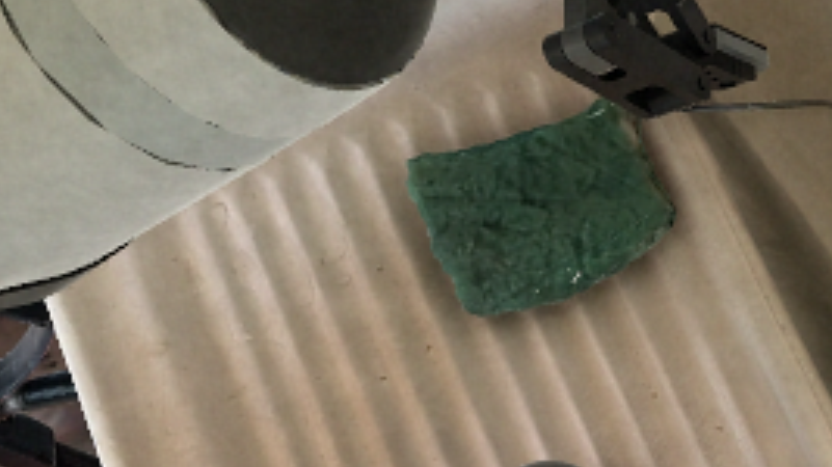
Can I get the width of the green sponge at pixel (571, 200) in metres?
About 0.105 m

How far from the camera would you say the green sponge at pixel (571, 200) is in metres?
About 0.715 m

